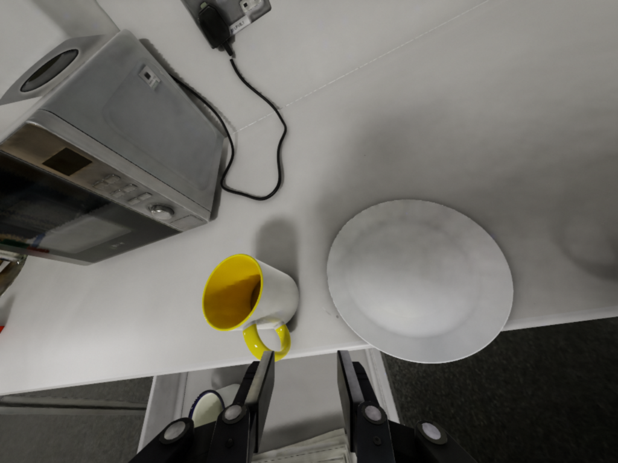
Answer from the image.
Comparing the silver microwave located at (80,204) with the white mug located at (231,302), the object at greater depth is the silver microwave.
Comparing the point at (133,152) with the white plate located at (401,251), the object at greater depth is the point at (133,152).
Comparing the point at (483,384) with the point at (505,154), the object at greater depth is the point at (483,384).
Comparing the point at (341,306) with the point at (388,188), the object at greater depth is the point at (388,188).
